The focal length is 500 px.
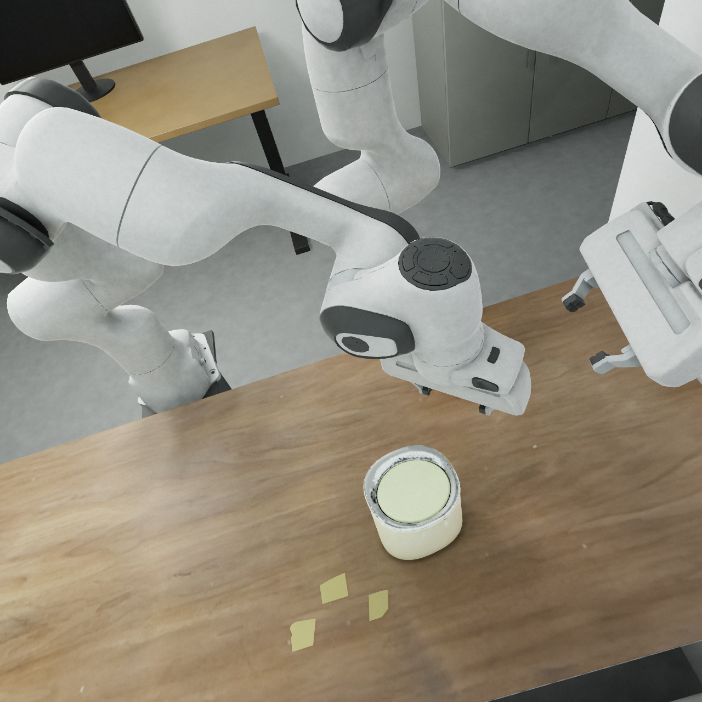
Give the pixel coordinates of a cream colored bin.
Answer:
(407, 478)

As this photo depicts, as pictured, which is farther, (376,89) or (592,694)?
(592,694)

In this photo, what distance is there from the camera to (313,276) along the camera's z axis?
2.242m

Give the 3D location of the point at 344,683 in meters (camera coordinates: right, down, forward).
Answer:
(-0.008, 0.434, 0.654)

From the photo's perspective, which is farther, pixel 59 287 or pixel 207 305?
pixel 207 305

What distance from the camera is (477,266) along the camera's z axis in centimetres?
208.4

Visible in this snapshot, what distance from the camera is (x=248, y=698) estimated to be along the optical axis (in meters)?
0.665

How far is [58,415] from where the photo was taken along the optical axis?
203.4 cm

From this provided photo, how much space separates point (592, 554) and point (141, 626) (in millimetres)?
660

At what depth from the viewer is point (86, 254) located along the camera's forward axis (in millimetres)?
724

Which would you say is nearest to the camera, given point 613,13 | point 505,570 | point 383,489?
point 613,13

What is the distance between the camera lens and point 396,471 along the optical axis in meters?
0.661

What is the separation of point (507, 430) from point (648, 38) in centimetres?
55.0

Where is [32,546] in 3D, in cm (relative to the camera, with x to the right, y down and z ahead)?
(-55.1, 33.8, 86.4)

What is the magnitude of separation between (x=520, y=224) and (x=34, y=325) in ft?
6.361

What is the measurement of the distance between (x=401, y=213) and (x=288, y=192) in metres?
1.925

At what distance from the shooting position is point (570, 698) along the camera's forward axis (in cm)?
117.9

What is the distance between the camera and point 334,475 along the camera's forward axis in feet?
2.737
